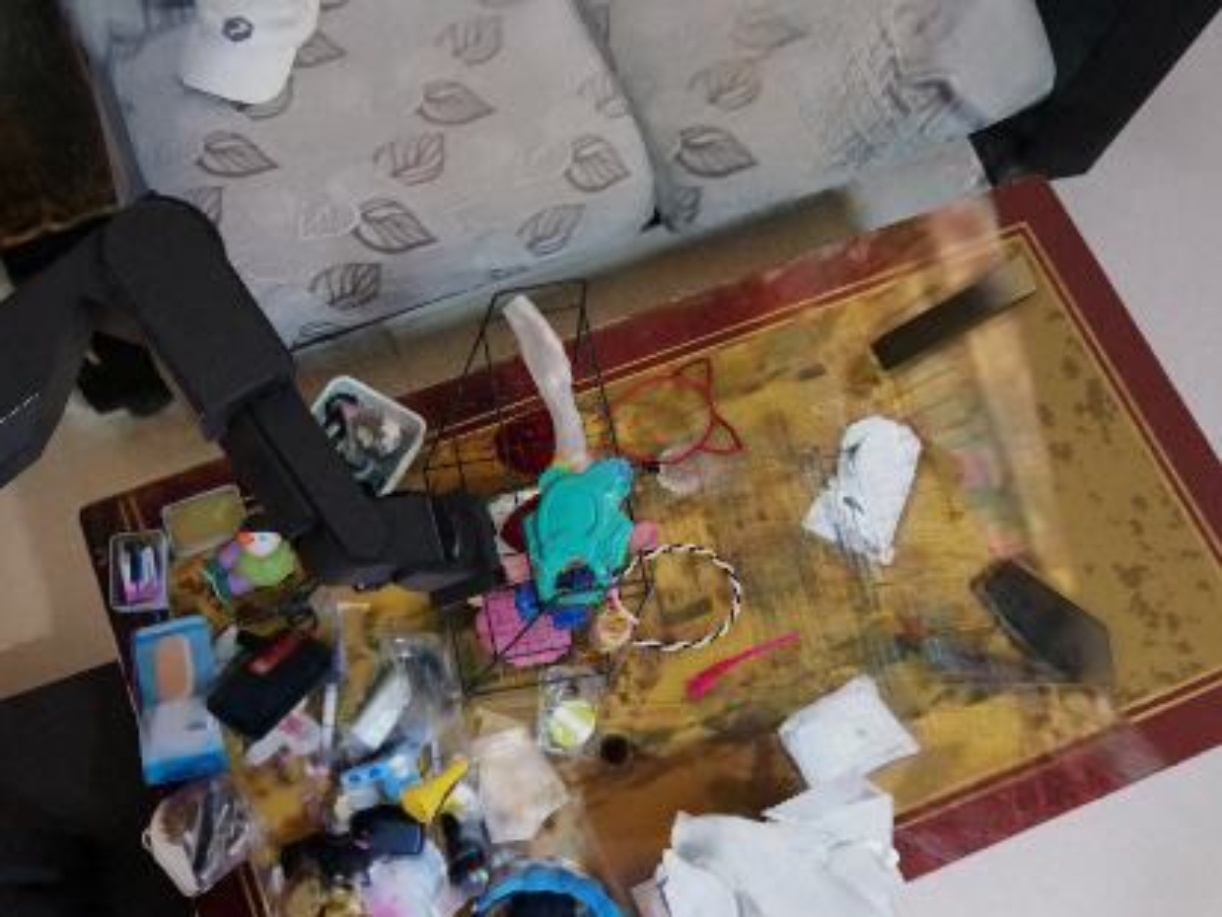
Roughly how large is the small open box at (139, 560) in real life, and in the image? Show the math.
Physical span ≈ 9.8 cm
Opposite edges: (139, 532), (139, 608)
Apparent span = 608 − 532 = 76 px
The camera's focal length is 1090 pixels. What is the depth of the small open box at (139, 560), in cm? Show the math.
Depth = focal length × physical span / apparent span = 1090 × 9.8 / 76 = 140.6 cm
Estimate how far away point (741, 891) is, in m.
1.007
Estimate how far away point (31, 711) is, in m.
1.549
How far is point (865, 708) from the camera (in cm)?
128.8
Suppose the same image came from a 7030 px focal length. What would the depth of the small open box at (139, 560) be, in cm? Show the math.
Depth = focal length × physical span / apparent span = 7030 × 9.8 / 76 = 906.5 cm
